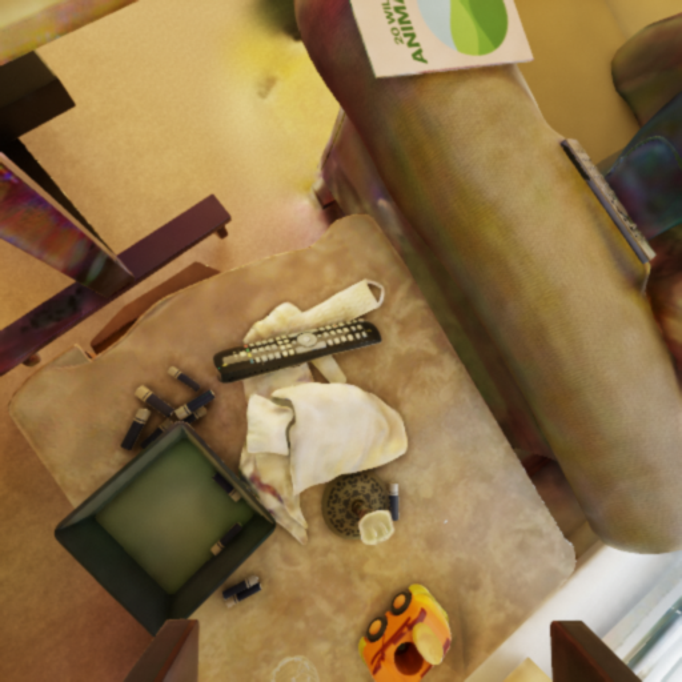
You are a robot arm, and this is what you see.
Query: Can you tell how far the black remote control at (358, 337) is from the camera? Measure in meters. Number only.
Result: 0.526
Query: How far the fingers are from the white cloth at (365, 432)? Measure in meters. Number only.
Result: 0.430
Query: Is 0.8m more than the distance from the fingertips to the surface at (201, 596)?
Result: Yes.
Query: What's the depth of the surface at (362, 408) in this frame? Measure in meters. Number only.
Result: 0.516
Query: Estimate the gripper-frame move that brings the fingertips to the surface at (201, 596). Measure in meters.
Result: left: 0.165, down: 0.185, forward: 0.368
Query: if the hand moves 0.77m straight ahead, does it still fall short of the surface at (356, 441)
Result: No.
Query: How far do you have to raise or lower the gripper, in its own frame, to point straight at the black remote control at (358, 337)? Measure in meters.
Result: up: 0.114
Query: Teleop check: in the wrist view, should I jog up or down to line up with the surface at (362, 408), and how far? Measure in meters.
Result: up: 0.022
